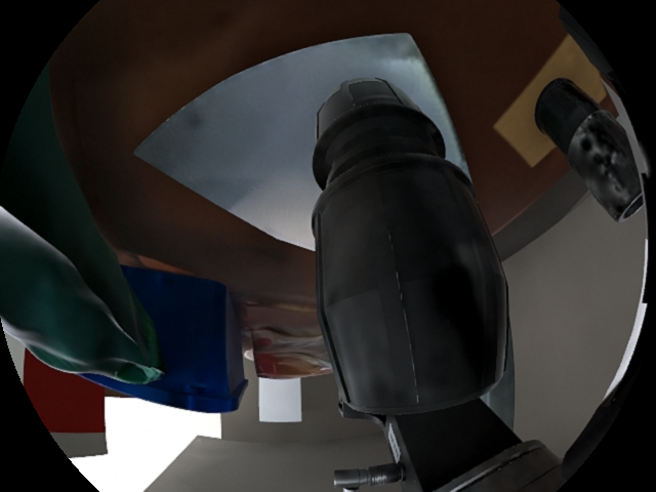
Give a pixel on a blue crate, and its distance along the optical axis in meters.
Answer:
(193,321), 0.244 meters

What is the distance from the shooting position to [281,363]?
369 millimetres

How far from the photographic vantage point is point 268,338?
31.3 cm

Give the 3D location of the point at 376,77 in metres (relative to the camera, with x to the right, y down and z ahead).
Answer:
(0.020, -0.071, 0.078)

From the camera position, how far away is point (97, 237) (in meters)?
0.14

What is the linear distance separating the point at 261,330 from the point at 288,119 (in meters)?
0.28

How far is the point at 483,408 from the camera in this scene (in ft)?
0.22

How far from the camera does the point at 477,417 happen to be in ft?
0.20

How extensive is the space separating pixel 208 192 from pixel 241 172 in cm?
3.1

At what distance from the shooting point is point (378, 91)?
6.2cm

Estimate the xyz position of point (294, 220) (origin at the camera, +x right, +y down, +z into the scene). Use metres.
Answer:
(-0.024, -0.018, 0.168)

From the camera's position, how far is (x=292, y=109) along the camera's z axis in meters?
0.09

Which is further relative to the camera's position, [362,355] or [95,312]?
[95,312]

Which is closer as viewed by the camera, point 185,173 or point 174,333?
point 185,173

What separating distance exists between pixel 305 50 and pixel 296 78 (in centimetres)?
1.3

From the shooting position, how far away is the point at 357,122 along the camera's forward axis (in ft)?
0.20

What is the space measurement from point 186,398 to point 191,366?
41 millimetres

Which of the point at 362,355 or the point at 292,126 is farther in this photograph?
the point at 292,126
